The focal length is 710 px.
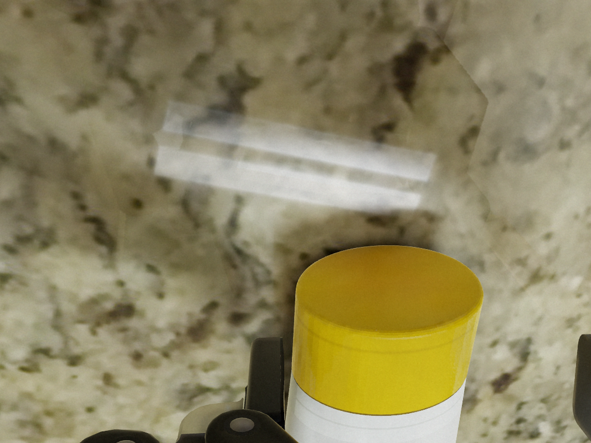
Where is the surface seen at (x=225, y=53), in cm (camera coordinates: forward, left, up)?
(14.8, 1.5, 3.5)

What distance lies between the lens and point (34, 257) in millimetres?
162

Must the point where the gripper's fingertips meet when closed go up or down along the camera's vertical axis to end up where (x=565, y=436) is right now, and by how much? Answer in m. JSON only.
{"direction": "down", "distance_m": 0.034}

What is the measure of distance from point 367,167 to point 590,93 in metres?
0.055

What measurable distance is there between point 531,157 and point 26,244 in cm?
12.1

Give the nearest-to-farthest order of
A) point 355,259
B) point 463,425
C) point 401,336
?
point 401,336
point 355,259
point 463,425

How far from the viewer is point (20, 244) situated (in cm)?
16.0

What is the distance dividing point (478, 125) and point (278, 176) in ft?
0.159

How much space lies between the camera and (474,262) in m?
0.185

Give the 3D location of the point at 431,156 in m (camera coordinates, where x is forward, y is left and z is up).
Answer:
(0.168, -0.032, 0.015)

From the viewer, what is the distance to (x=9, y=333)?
17.0cm

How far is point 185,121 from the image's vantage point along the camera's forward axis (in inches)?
6.02

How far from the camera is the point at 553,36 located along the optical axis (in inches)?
6.25

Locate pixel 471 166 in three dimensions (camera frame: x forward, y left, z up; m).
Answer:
(0.171, -0.042, 0.013)

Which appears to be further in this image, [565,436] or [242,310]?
[565,436]

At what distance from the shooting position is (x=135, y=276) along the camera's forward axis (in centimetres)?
16.9

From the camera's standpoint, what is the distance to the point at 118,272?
16.8cm

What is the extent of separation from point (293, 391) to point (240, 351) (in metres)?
0.020

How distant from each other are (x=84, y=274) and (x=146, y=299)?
0.053 feet

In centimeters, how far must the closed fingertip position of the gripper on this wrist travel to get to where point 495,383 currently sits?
4.9

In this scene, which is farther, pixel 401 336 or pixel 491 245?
pixel 491 245

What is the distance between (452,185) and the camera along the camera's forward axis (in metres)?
0.173

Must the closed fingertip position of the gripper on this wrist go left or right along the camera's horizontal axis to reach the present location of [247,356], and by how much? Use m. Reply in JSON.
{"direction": "left", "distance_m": 0.043}

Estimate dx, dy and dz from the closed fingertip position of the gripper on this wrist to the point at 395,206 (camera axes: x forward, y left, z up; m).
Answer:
(0.003, 0.006, 0.037)

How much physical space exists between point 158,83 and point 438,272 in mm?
76

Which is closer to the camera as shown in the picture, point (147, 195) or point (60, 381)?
point (147, 195)

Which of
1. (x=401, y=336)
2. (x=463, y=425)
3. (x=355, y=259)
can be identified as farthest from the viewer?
(x=463, y=425)
